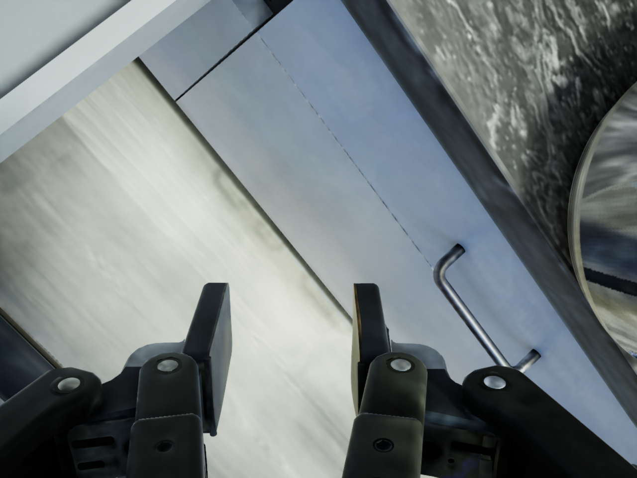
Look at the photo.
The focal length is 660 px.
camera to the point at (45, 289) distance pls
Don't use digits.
one hundred six centimetres

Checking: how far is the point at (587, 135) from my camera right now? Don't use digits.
thirty-one centimetres

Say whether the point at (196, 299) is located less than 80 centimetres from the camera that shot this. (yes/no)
no

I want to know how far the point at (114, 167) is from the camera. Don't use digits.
one hundred eight centimetres

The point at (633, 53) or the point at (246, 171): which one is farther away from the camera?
the point at (246, 171)

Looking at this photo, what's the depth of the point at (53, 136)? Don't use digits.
one hundred four centimetres

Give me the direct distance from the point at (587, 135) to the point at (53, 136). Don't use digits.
ninety-two centimetres

